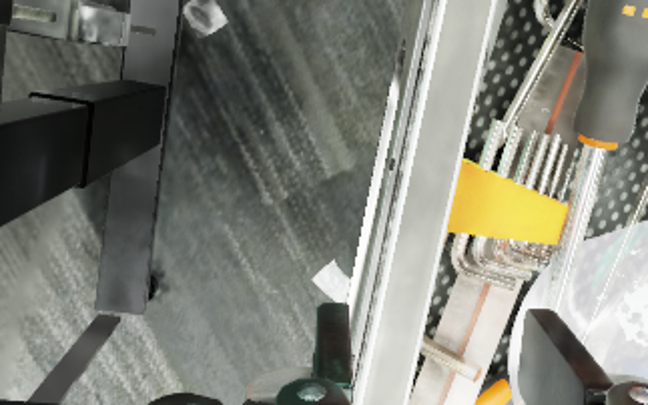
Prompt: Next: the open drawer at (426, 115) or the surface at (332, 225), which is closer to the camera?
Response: the open drawer at (426, 115)

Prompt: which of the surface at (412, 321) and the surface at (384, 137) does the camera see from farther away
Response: the surface at (384, 137)

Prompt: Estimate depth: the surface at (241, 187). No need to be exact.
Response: around 41 inches

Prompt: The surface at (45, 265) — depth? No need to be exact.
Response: around 42 inches

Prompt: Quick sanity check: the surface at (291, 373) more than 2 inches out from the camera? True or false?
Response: true

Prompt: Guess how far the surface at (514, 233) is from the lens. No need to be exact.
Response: around 10 inches

